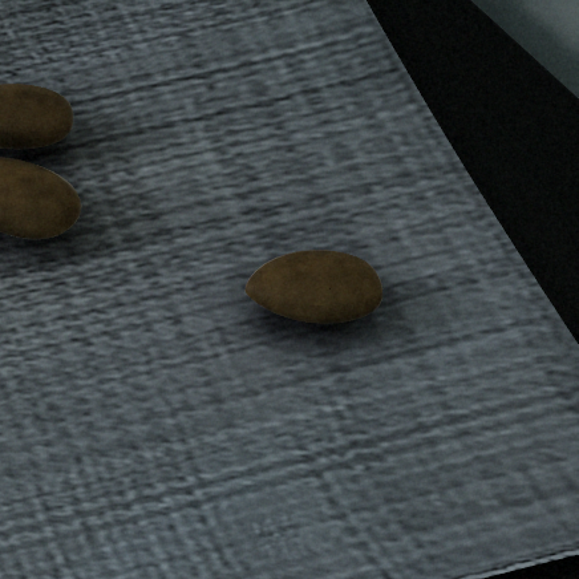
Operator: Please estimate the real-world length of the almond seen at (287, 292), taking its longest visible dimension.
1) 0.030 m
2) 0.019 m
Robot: 2
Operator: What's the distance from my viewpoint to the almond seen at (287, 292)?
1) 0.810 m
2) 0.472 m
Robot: 2
